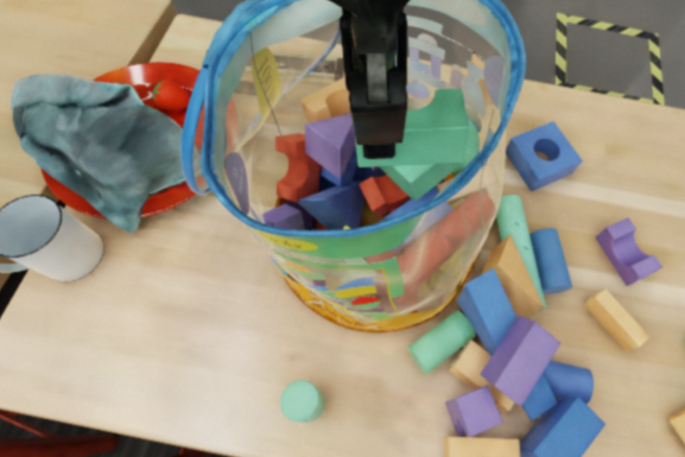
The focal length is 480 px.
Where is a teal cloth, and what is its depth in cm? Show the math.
Position in the image: (78, 134)
Edge pixels: (59, 181), (134, 89)
Size in pixels = √((134 − 59)² + (181 − 89)²) = 119 px
Actual size ≈ 15.1 cm
Distance from the camera = focal length × actual size ÷ size in pixels = 480 × 15.1 ÷ 119 = 60.9 cm
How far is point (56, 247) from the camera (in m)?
0.522
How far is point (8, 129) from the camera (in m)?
0.677
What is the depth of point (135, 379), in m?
0.542
